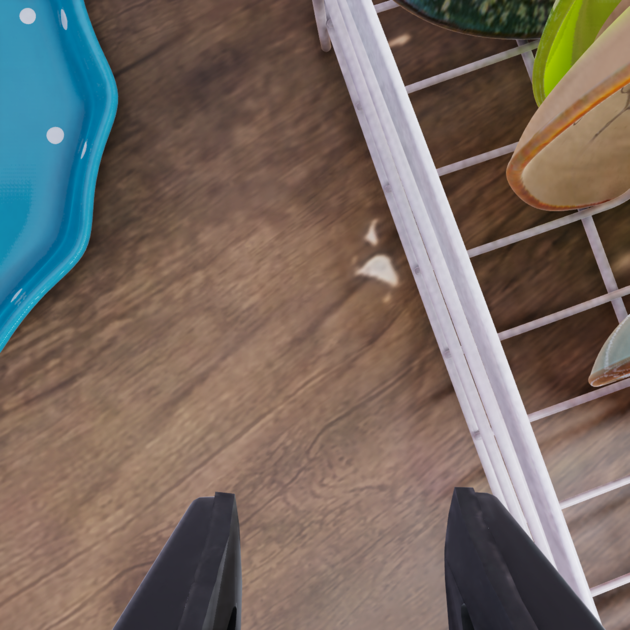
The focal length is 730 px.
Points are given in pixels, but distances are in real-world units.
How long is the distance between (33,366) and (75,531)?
0.059 meters

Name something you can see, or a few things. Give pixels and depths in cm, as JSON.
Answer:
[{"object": "white wire dish rack", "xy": [350, 30], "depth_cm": 18.9}]

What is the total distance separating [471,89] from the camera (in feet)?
0.904

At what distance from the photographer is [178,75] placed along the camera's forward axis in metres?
0.265

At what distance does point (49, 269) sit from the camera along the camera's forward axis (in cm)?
23.2

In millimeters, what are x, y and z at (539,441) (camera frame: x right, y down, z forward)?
(83, 47, 270)

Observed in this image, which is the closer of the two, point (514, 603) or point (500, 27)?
point (514, 603)

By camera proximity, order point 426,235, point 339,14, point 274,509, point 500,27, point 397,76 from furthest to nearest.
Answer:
point 274,509, point 500,27, point 339,14, point 426,235, point 397,76

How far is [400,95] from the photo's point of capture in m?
0.150

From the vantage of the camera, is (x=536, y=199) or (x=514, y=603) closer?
(x=514, y=603)

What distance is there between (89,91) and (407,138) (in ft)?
0.446

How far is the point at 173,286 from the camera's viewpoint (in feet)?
0.854

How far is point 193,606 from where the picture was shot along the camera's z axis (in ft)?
0.244

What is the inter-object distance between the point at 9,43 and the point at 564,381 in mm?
232

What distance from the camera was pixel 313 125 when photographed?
0.881 ft

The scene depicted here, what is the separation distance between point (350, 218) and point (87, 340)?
10.4 centimetres

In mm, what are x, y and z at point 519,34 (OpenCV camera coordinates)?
(69, -94, 245)

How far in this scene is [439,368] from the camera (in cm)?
26.8
